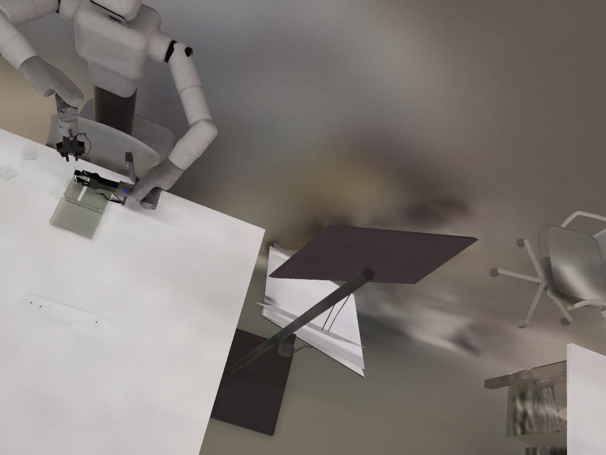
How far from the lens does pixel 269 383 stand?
8.941 ft

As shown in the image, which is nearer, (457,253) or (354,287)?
(354,287)

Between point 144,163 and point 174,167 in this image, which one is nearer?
point 174,167

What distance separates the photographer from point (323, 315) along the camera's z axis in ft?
6.86

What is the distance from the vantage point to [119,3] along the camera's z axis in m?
1.65

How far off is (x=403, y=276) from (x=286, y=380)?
1.27 metres

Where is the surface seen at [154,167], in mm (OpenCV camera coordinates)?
(-535, -215, 1930)

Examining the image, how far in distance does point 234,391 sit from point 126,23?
1734 millimetres

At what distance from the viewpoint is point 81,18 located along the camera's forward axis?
5.885 ft

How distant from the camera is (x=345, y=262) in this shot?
156.3 centimetres

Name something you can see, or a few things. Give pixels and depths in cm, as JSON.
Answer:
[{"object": "screen stand", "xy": [369, 256], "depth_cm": 153.1}]

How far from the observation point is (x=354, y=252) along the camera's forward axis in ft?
4.81

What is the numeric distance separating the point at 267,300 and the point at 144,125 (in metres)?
1.33

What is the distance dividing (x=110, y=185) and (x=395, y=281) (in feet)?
3.47

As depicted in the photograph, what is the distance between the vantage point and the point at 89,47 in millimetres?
1891

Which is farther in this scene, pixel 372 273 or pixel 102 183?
pixel 102 183

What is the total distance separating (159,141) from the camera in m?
2.81

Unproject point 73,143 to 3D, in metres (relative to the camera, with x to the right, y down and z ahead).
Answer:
(-0.772, -0.283, 1.797)
